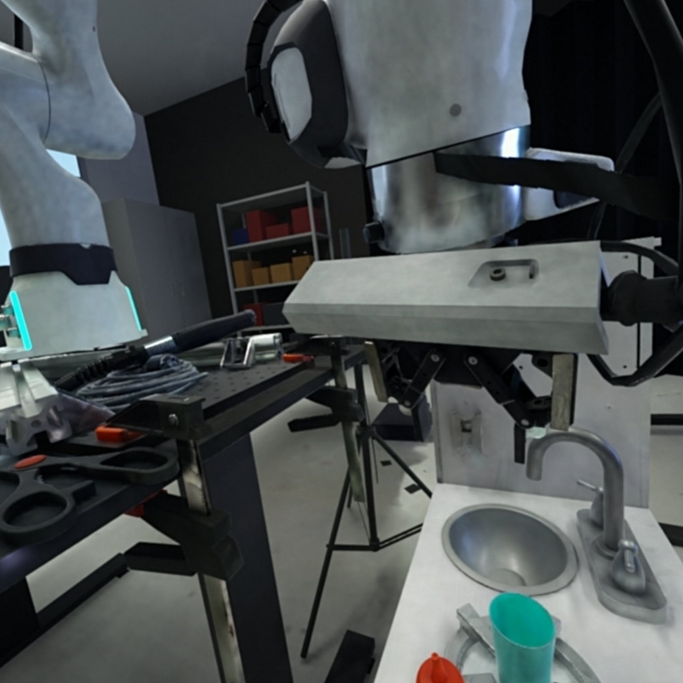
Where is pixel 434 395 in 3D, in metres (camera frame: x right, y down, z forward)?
(0.161, 0.094, 0.600)

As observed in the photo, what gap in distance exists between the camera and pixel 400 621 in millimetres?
377

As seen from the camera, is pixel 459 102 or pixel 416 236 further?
pixel 416 236

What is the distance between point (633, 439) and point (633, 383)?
1.569 feet

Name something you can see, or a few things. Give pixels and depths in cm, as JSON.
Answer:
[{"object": "gray faucet spout", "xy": [613, 508], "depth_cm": 40.0}, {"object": "faucet handle", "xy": [623, 574], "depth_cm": 36.2}, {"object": "teal cup", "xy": [511, 628], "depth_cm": 30.8}, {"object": "gray sink bowl", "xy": [512, 553], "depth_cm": 51.1}, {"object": "black cylindrical handle", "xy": [187, 341], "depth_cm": 49.6}, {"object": "scissors", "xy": [106, 468], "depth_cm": 23.4}]

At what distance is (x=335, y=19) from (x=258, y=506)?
49.4 cm

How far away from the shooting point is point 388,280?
15.6cm

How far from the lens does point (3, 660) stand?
2.743 ft

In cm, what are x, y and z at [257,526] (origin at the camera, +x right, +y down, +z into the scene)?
(-11.2, 24.8, 46.4)

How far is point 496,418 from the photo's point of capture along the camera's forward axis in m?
0.56

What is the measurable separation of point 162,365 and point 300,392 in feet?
0.60

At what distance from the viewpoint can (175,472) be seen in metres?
0.23

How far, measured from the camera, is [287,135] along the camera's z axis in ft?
0.80

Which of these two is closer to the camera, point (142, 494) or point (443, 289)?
point (443, 289)

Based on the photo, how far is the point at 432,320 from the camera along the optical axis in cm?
13.7

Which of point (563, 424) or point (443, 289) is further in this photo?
point (563, 424)

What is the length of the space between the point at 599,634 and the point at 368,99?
502mm

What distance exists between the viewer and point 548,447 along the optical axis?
0.43 m
